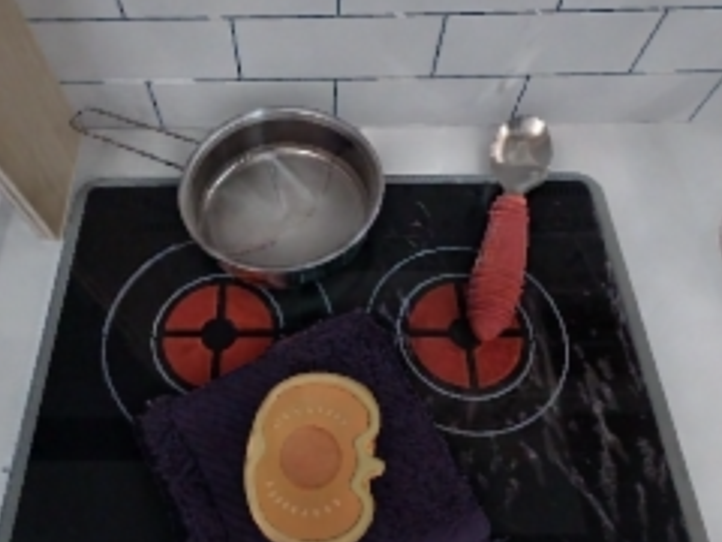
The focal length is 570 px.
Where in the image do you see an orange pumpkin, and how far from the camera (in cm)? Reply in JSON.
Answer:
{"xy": [287, 465], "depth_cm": 19.6}

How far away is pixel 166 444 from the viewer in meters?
0.220

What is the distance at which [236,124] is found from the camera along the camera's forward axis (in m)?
0.282

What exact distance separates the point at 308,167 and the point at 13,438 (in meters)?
0.192

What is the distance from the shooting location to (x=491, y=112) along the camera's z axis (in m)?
0.326

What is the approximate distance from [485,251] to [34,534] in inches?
8.93

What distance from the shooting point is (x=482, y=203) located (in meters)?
0.303

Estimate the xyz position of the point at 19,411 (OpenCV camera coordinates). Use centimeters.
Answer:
(-15.6, 6.2, 23.7)

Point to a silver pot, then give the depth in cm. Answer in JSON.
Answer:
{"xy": [278, 233], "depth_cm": 28.4}

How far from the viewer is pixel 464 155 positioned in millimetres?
323

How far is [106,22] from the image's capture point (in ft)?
0.830

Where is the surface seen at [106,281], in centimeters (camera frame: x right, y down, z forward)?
(-12.9, 0.5, 26.5)

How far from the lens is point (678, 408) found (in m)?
0.264

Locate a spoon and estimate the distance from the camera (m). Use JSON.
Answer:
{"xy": [497, 302], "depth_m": 0.261}

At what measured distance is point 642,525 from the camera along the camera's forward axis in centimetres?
23.5
